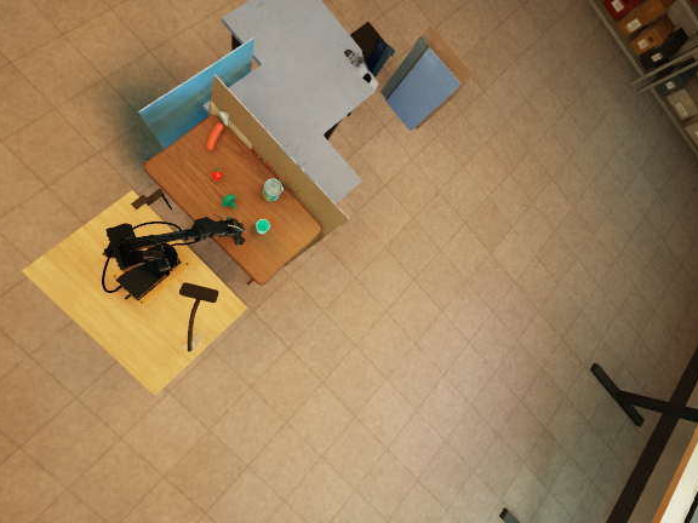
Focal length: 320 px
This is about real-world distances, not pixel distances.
Euclidean point (448, 390)–point (136, 3): 3.07 m
sensor-to-flattened carton at pixel (252, 137) distance: 1.17 m
point (136, 3) distance from viewpoint: 1.78 m
range offset point (110, 17) behind point (104, 246): 0.69 m
3D distance between the flattened carton at pixel (252, 137) and point (102, 355): 1.36 m
depth to point (102, 355): 1.56 m
point (171, 310) distance from lens: 1.08 m
estimated 3D distance, point (104, 246) to point (171, 310): 0.31 m
